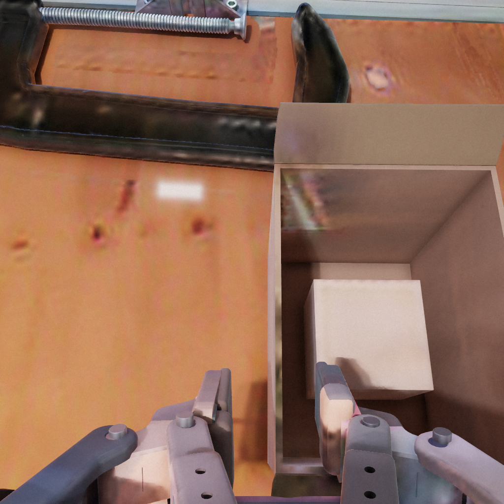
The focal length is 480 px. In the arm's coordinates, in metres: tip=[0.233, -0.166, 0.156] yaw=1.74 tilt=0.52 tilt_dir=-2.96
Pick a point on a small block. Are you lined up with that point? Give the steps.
Small block: pixel (359, 335)
Where the gripper would land: (266, 414)
Offset right in the picture ≈ 0.048 m
Offset up in the picture ≈ 0.036 m
Picture right, in the arm's axes = (cos(yaw), sin(yaw)) = (cos(1.74), sin(1.74)) = (-0.168, 0.986)
Picture up, in the arm's axes = (-sin(yaw), cos(yaw)) = (-0.986, -0.168)
Move = offset right · picture right + offset up · picture up = 0.048 · (-0.168, 0.986) + 0.036 · (-0.986, -0.168) = (-0.044, 0.041) m
Goal = tip + move = (0.233, -0.166) + (-0.044, 0.041) = (0.189, -0.125) m
Distance to move = √((-0.044)² + 0.041²) = 0.060 m
Lined up (within 0.02 m)? 0.060 ≥ 0.02, so no
